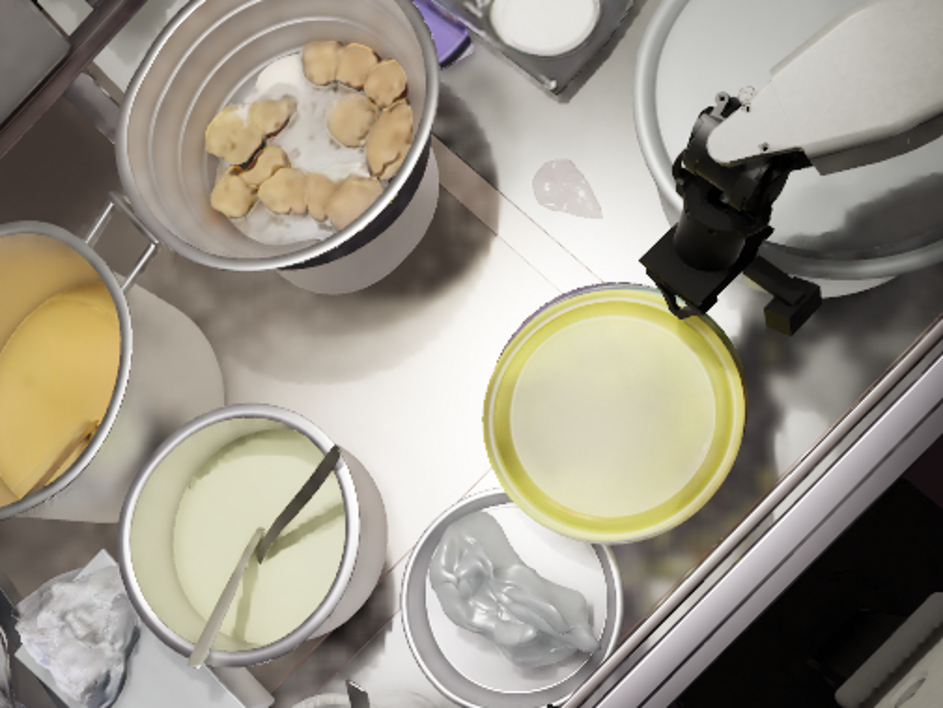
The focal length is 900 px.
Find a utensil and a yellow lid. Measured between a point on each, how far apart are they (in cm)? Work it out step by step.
Utensil: pixel (204, 647), depth ≈ 91.3 cm
Yellow lid: pixel (654, 410), depth ≈ 87.9 cm
Gap across the image ≈ 51.0 cm
Depth gap = 91.3 − 87.9 = 3.4 cm
Straight-line distance = √(gap across the image² + depth gap²) = √(51.0² + 3.4²) = 51.1 cm
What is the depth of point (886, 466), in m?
0.847
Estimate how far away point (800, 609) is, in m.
1.385
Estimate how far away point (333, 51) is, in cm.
101.2
